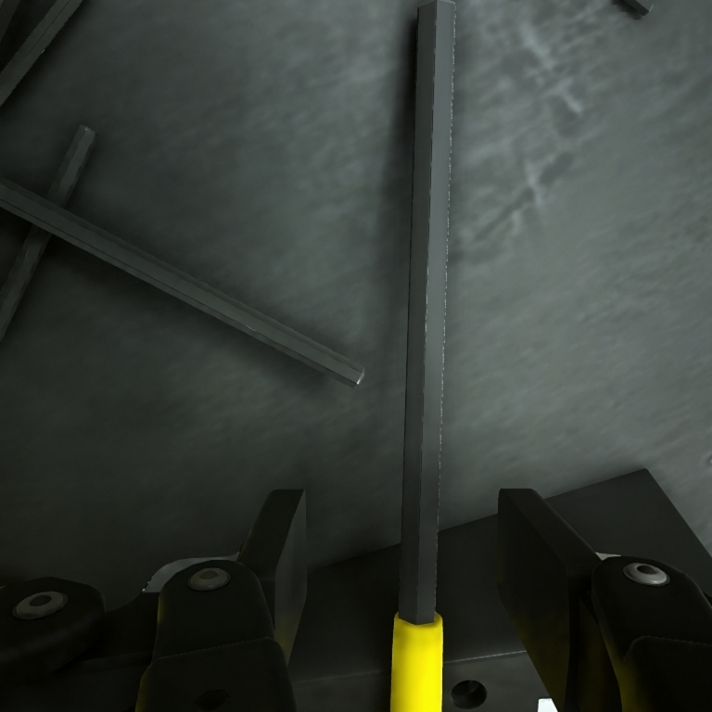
How far is pixel (181,323) from where the picture was taken, in cm? Round it.

It's about 14 centimetres away.

Which is the more distant of pixel (636,271) and pixel (654,572)?

That would be pixel (636,271).

Kindly provide the distance between pixel (636,271) and pixel (289,579). Use cm. Round it.

Estimated: 12 centimetres.

Checking: how far is pixel (37,654) from my camera right now, in cm? Round it.

6 centimetres from the camera.

Give the depth of pixel (290,337) relative to the camera. Use cm. Round it.

About 13 centimetres.

